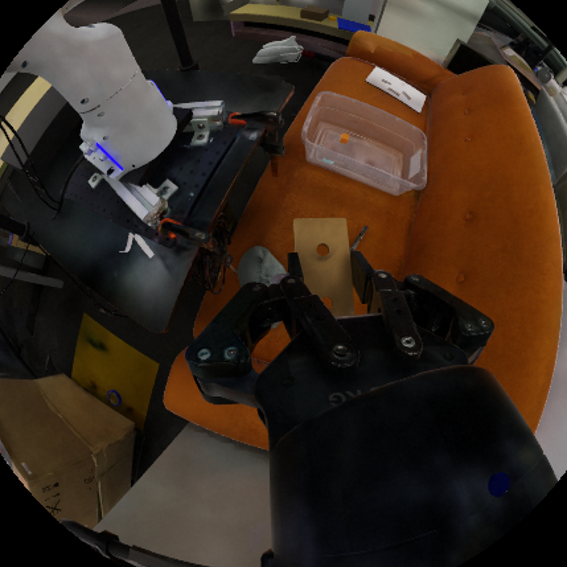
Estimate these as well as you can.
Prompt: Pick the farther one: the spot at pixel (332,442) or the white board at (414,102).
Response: The white board at (414,102) is farther.

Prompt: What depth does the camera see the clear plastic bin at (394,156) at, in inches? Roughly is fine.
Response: I'd estimate 28 inches.

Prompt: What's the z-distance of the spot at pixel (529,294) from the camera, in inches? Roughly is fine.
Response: Maybe 12 inches.

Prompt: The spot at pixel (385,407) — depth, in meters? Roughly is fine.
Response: Depth: 0.04 meters.

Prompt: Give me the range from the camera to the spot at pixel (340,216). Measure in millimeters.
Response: Approximately 690 millimeters.

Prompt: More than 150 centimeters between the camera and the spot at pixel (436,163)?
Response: No

